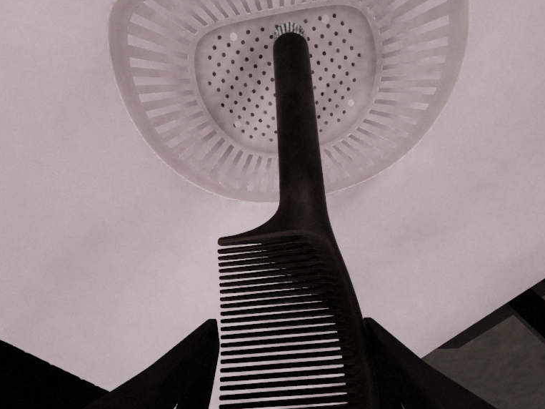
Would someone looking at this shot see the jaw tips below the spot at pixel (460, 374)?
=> no
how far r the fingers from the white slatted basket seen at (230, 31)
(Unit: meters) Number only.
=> 0.182
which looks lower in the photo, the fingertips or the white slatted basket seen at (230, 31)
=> the fingertips
